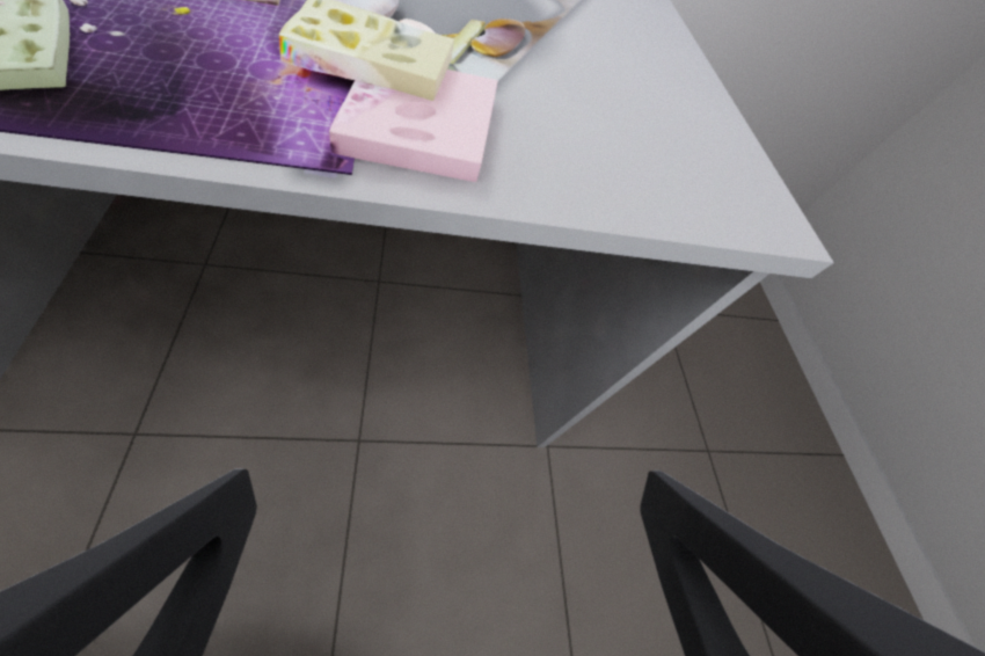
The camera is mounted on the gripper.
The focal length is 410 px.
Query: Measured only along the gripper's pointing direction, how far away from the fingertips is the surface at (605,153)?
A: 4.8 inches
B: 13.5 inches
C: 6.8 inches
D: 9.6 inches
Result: B
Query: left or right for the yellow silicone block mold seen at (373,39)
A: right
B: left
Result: B
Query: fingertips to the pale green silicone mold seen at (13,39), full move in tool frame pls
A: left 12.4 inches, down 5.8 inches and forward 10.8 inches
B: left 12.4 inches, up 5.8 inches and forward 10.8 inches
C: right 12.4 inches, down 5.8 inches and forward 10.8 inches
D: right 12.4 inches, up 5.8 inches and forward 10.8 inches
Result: B
